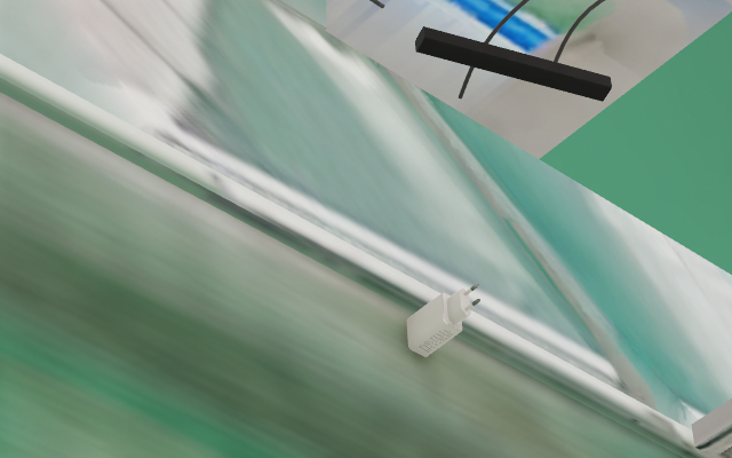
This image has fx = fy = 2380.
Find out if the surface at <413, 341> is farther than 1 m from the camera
Yes.
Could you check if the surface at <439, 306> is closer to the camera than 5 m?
Yes.
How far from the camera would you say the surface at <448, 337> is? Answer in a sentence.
I'd estimate 2.27 m.
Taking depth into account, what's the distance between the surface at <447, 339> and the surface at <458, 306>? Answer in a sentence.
It's about 0.04 m.
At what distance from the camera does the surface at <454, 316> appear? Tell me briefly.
2.26 m, roughly.
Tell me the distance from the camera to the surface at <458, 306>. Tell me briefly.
2.26 m.
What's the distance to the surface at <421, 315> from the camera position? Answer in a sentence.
The camera is 2.29 m from the surface at <421, 315>.
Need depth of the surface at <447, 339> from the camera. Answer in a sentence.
It's roughly 2.28 m from the lens.
